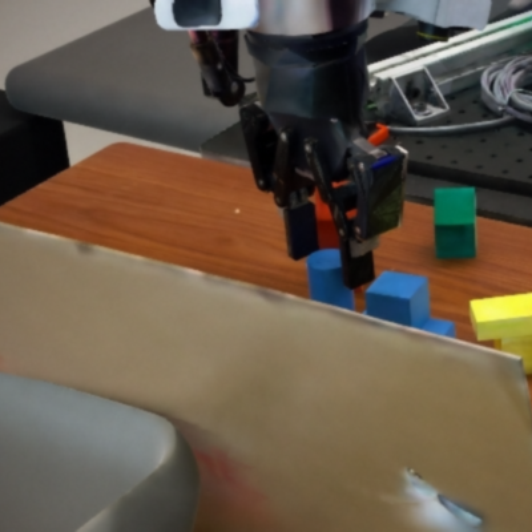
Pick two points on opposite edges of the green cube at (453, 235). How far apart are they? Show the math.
Real size: about 3.0 cm
Opposite edges: (434, 236), (475, 234)
Size in pixels = sqrt((475 - 434)^2 + (236 - 234)^2) = 41 px
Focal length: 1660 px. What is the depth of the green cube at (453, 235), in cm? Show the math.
Depth = focal length * real size / size in pixels = 1660 * 3.0 / 41 = 121.5 cm
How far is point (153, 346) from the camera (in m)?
0.944
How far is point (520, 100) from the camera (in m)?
1.494
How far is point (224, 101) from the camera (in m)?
1.586
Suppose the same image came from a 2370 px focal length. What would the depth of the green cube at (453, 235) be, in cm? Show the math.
Depth = focal length * real size / size in pixels = 2370 * 3.0 / 41 = 173.4 cm
